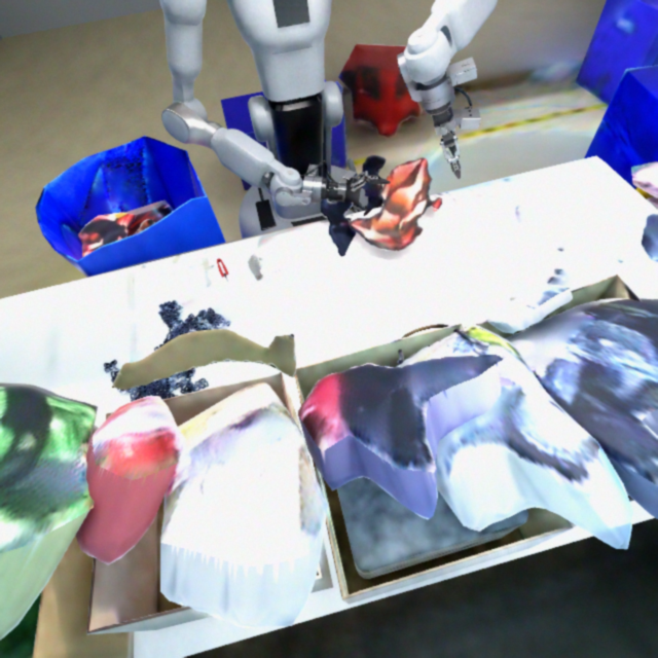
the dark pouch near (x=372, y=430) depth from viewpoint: 57.0 centimeters.
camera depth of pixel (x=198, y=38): 104.3 centimeters.
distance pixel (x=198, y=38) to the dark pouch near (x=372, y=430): 105.9 centimeters.
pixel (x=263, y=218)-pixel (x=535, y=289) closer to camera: Pixel (x=535, y=289).
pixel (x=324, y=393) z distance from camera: 65.9 centimeters.
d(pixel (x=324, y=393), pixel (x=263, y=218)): 114.4 centimeters.
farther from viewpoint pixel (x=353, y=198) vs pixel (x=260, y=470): Pixel (x=353, y=198).
